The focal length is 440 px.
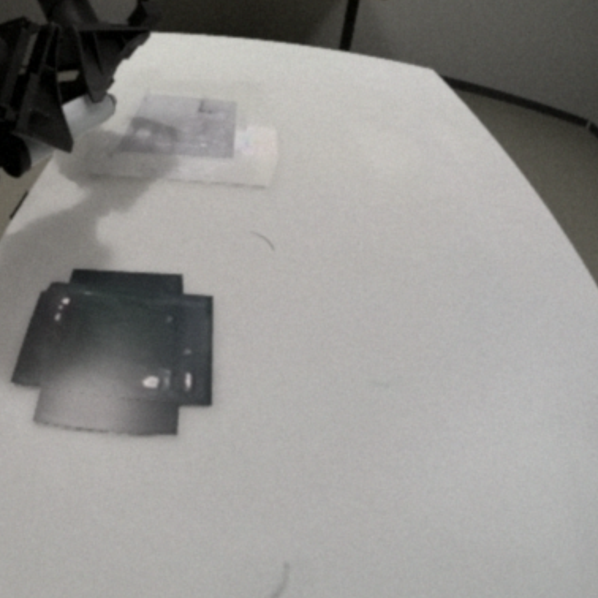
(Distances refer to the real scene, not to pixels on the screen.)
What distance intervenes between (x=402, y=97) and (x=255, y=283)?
589 millimetres

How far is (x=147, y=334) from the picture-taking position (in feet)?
1.079

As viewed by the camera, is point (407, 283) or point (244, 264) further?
point (407, 283)

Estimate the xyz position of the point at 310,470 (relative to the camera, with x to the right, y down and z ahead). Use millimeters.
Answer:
(11, 117, 289)

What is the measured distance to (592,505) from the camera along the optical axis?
0.300m

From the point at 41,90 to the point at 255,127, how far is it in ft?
1.085

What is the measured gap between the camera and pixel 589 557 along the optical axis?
268mm

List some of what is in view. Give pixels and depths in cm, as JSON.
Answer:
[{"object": "air pump", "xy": [7, 147], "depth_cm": 30.0}, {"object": "clear plastic sheet", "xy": [181, 114], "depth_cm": 57.5}, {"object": "dark cross-shaped sheet", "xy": [105, 374], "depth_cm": 29.8}]

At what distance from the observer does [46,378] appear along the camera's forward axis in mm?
282

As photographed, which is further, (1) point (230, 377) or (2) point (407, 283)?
(2) point (407, 283)

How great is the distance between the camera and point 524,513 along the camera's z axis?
29.0 centimetres

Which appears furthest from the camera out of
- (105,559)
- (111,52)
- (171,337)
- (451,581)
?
(111,52)

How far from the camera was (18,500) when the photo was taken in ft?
0.733

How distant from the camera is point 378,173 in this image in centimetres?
56.1

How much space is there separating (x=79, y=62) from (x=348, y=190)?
1.092ft

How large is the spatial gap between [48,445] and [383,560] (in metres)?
0.234

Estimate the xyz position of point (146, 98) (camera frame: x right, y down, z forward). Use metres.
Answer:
(-0.226, -0.304, 0.595)

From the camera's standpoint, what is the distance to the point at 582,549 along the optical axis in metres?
0.273
